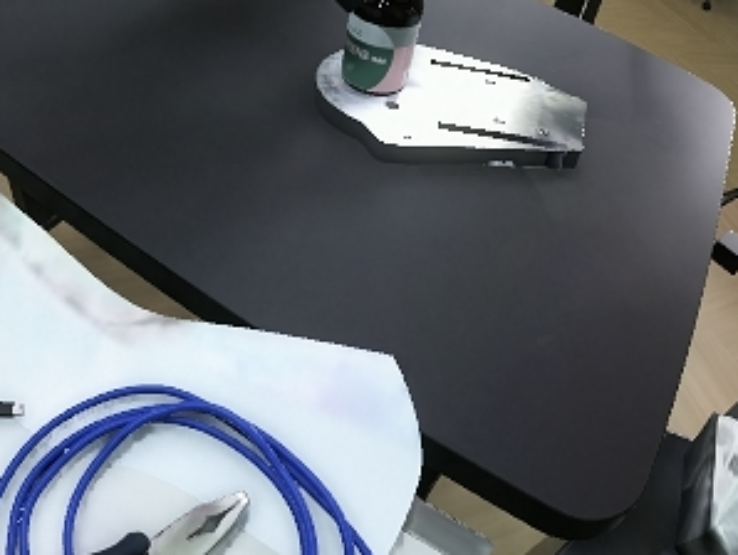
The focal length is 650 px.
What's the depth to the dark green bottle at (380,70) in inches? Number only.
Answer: 21.8
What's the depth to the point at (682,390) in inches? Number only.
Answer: 55.1
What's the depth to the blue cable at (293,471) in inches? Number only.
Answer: 15.0
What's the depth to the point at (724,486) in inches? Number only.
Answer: 15.5
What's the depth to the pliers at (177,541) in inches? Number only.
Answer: 13.3
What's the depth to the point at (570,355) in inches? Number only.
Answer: 17.7
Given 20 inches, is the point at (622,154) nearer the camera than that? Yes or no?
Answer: no
